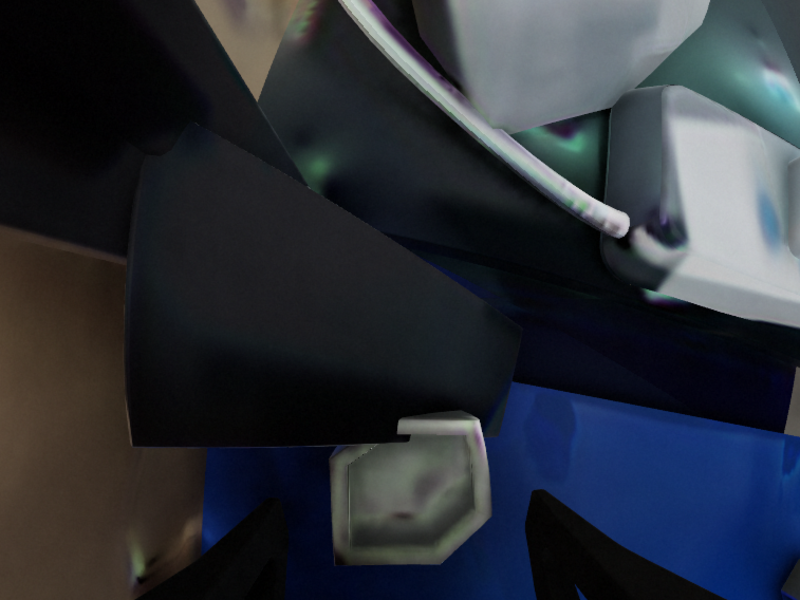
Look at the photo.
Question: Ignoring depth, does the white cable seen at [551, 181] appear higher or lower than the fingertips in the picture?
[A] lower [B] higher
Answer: B

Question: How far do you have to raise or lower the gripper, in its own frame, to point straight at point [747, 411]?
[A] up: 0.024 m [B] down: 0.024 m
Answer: B

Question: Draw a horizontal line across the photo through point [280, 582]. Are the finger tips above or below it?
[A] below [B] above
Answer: B

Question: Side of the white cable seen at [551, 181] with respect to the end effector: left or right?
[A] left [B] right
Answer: B

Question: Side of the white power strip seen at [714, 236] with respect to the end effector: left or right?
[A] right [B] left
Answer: A

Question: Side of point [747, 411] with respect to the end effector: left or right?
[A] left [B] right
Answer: B

